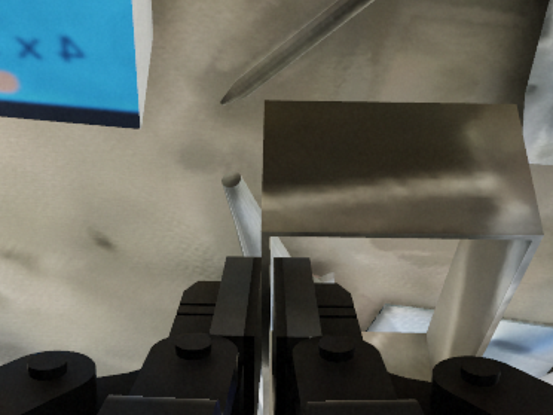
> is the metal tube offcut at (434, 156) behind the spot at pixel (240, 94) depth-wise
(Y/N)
N.
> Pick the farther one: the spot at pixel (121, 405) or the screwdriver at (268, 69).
The screwdriver at (268, 69).
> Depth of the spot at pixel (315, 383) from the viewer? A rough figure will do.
10 cm.
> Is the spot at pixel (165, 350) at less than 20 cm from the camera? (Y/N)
Y.
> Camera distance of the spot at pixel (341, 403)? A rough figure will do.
9 cm.
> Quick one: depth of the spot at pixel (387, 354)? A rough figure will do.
20 cm.
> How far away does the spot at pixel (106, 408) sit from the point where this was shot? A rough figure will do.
9 cm.
